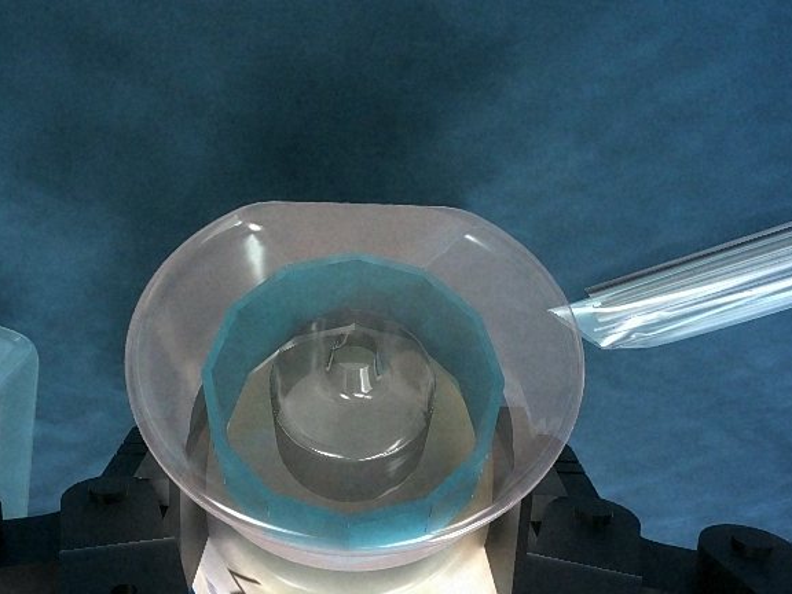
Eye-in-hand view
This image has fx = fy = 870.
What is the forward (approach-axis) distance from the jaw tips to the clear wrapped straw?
1.9 centimeters.

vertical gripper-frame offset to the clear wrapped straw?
2.8 centimeters up.

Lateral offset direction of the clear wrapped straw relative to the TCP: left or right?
Right.

